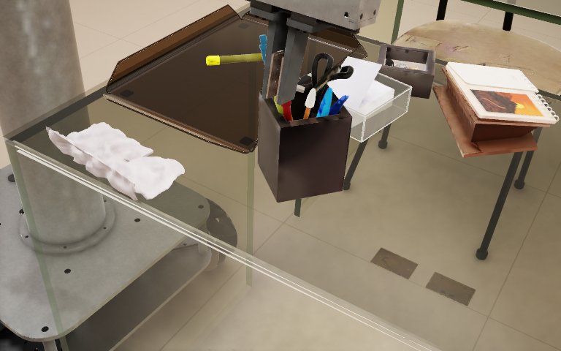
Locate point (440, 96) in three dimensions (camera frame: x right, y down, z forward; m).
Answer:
(0.227, -0.111, 0.880)

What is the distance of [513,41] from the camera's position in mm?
1720

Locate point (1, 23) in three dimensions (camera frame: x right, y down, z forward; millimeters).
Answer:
(-432, -236, 964)

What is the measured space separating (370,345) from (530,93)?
0.81 m

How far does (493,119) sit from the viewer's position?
2.494 ft

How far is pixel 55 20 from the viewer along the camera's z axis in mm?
1003

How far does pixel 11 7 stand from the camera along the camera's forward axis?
3.122 ft

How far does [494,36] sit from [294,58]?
1328 mm

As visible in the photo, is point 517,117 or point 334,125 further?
point 517,117

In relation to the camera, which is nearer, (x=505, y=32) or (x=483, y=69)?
(x=483, y=69)

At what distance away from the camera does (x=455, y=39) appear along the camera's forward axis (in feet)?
5.60

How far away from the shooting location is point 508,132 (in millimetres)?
792

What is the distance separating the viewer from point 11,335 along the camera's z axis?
4.109 feet

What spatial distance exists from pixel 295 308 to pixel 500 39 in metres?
0.93

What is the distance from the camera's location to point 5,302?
114.4 cm

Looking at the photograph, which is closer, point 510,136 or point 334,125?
point 334,125

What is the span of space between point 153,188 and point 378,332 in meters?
0.95
